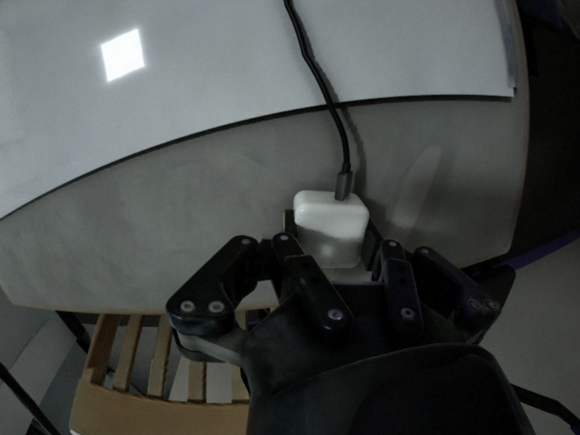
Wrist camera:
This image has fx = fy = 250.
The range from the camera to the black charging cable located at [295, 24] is 12 cm.
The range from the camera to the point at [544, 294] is 88 cm.
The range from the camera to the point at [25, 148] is 14 cm.
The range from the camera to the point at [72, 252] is 19 cm.
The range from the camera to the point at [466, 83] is 13 cm.
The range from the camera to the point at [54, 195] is 16 cm.
